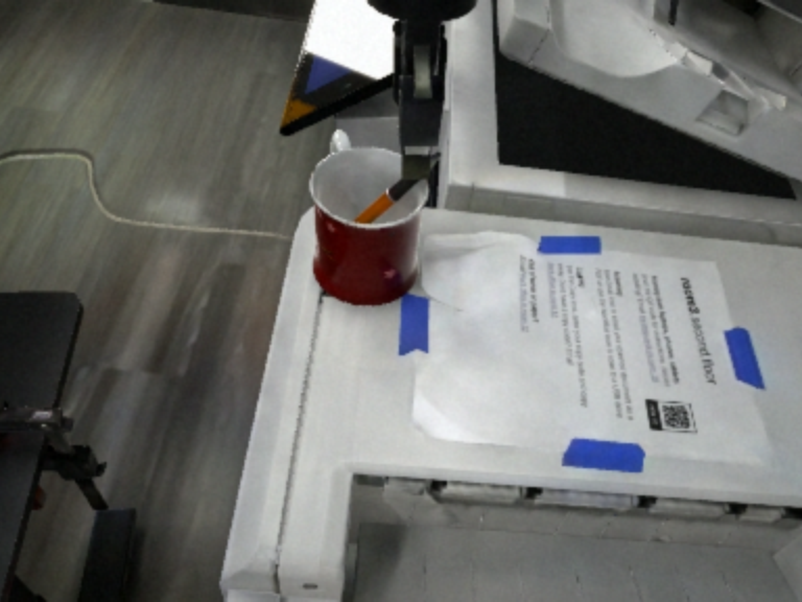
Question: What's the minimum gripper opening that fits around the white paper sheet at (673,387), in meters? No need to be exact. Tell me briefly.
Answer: 0.30 m

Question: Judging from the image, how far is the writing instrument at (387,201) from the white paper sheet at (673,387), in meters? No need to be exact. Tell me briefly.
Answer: About 0.27 m, straight-line.

